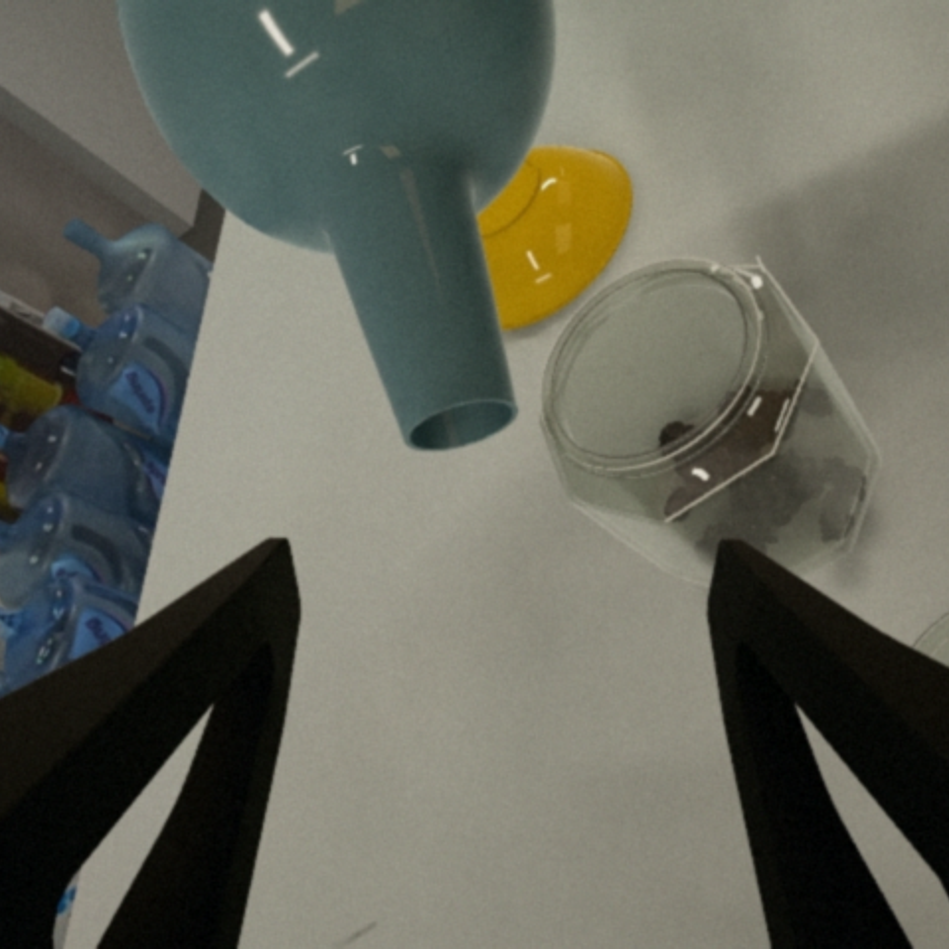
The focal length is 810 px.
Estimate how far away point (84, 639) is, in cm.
153.8
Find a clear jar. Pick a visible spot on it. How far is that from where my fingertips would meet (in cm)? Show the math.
Where the fingertips would meet: pixel (503, 571), depth: about 11.7 cm
Clear jar: pixel (718, 329), depth: about 37.8 cm
Forward = object depth - fingertip depth = 37.8 - 11.7 = 26.1 cm
Right of the fingertips: about 10.1 cm
Down from the fingertips: about -8.2 cm
Total distance = sqrt(forward^2 + right^2 + down^2) = sqrt(26.1^2 + 10.1^2 + (-8.2)^2) = 29.2 cm
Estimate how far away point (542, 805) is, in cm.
39.9
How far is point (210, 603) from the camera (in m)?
0.088
